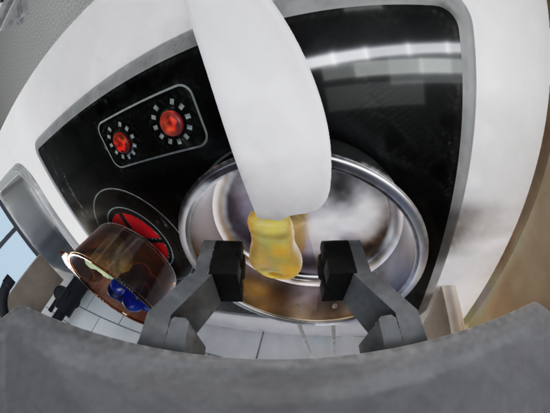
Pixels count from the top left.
The spot at 28,93 is on the left or the right of the end effector?
Left
find the forward offset of the spot at 28,93 from the fingertips along the approach axis
No need to be exact.
Roughly 0.07 metres
The spot at 373,114 on the left side of the tool?
Nope
How much does the wrist need to advance for the fingertips to be even with the spot at 306,22? No need to be exact.
Roughly 0.02 metres
aim check on the spot at 306,22, tolerance 0.03 metres
Nope
